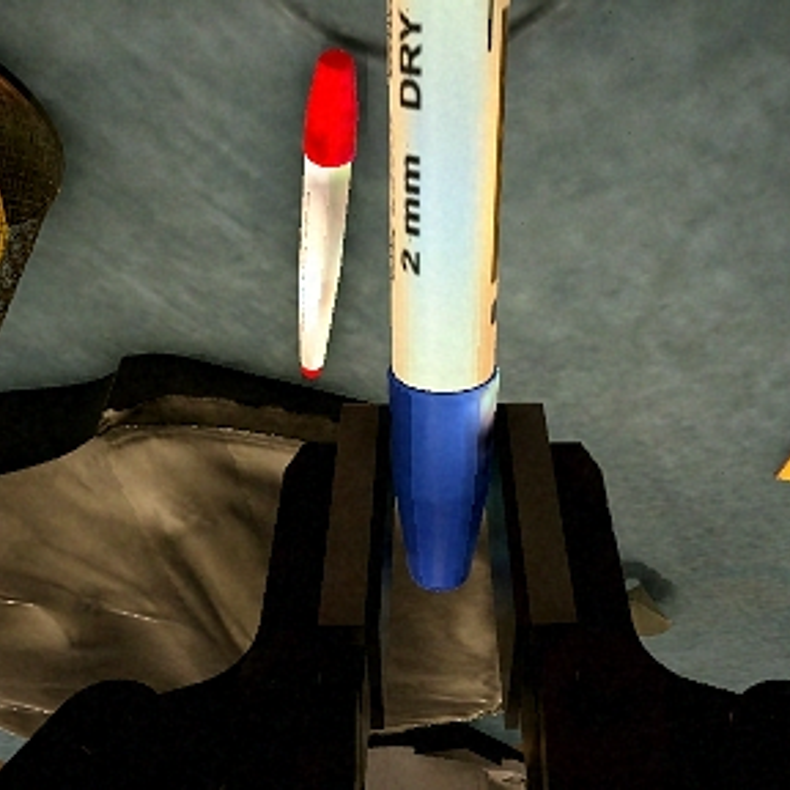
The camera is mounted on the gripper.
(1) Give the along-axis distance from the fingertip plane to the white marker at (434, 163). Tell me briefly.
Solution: 0.007m.
